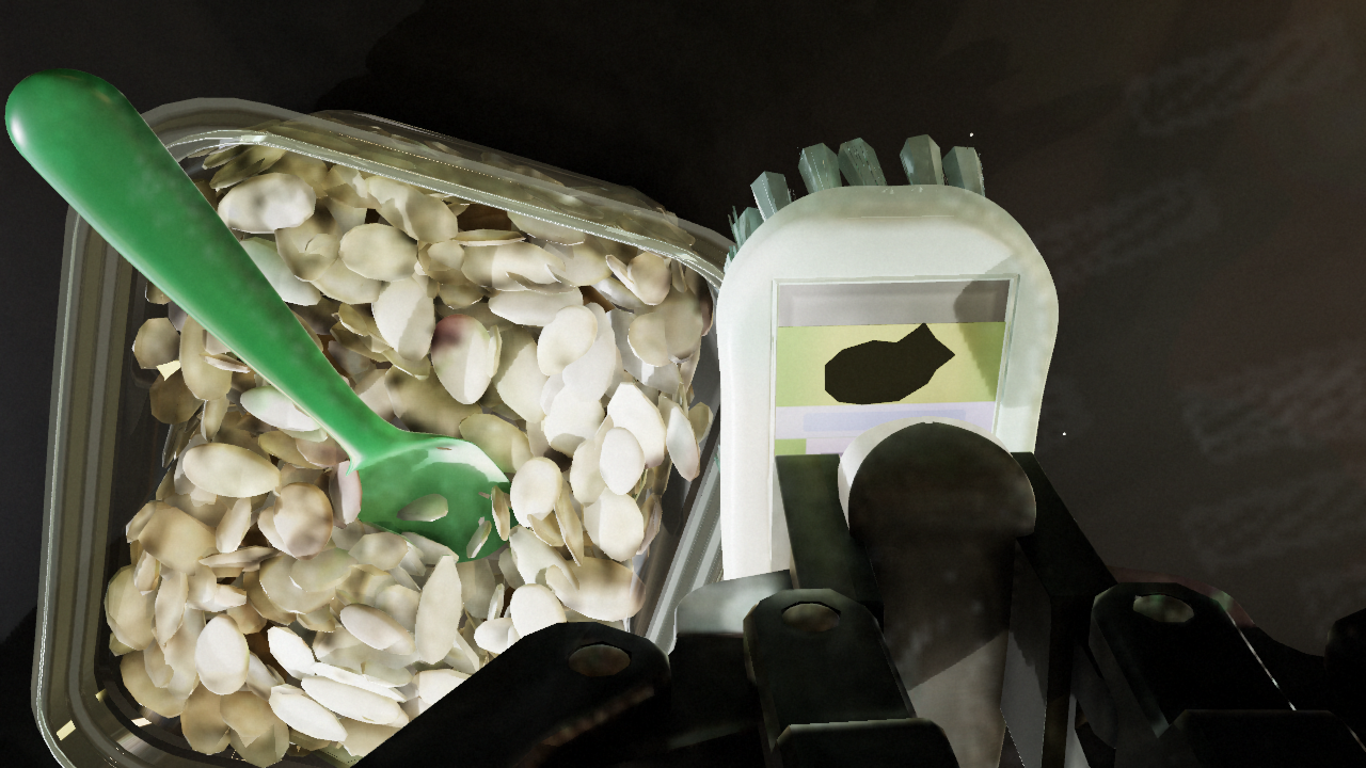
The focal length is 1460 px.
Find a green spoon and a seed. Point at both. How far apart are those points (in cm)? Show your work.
Green spoon: at (187, 246), depth ≈ 26.9 cm
Seed: at (393, 640), depth ≈ 33.7 cm
Difference in the image plane ≈ 8.8 cm
Depth difference = 33.7 - 26.9 = 6.8 cm
Distance = √(difference in the image plane² + depth difference²) = √(8.8² + 6.8²) = 11.1 cm
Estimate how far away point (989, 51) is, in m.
0.320
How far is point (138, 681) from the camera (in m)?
0.350
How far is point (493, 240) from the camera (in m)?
0.300
